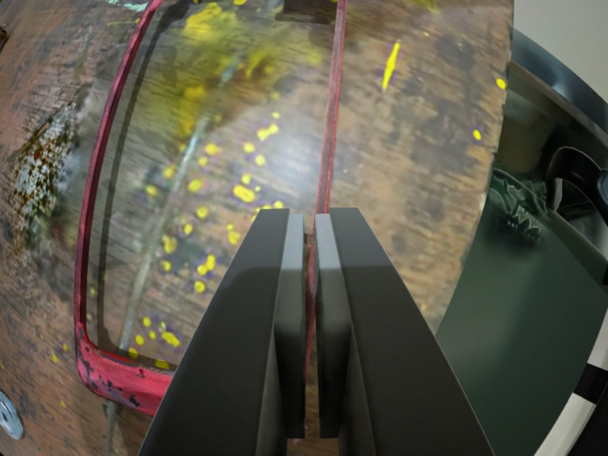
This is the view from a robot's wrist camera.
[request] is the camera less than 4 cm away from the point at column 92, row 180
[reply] no
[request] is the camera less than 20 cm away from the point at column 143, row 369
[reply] yes
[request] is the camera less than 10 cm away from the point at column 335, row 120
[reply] yes
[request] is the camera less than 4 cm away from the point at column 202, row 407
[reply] yes
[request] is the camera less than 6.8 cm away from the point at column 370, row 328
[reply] yes
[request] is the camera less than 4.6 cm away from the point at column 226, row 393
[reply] yes
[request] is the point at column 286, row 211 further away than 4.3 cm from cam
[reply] yes
